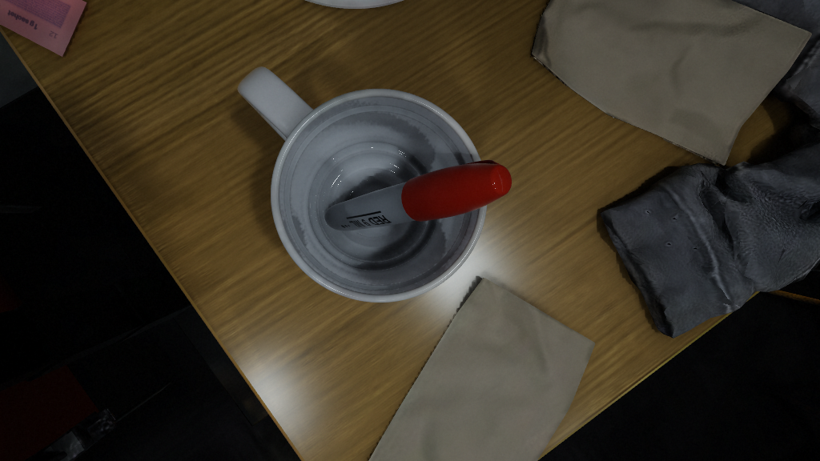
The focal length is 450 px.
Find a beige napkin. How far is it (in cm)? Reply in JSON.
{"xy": [488, 389], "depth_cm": 30.5}
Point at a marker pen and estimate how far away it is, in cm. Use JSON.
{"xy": [362, 209], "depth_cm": 22.9}
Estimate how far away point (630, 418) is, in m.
1.16
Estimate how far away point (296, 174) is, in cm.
20.5
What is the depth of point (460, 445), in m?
0.30
